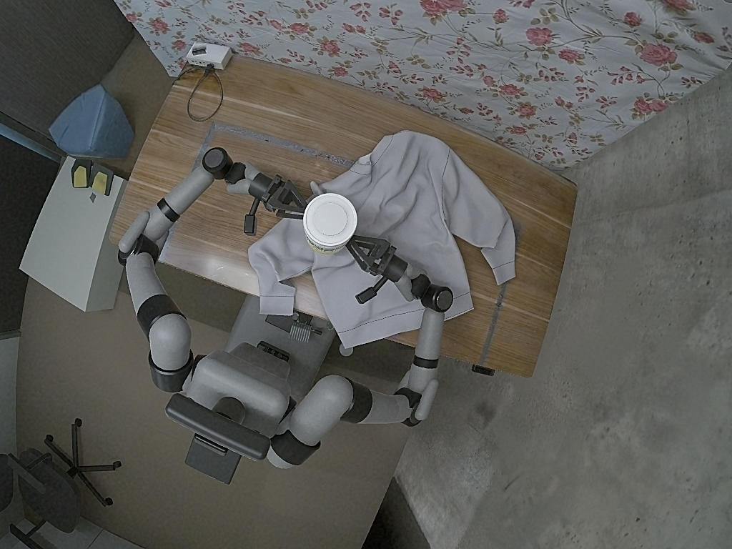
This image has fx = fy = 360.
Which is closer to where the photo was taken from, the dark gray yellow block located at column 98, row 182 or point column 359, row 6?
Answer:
point column 359, row 6
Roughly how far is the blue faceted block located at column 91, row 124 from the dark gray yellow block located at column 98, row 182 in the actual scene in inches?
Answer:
11.9
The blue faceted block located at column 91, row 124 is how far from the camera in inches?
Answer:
51.2
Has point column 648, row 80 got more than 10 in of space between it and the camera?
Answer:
Yes.
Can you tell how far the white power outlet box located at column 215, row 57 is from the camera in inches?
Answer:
37.3
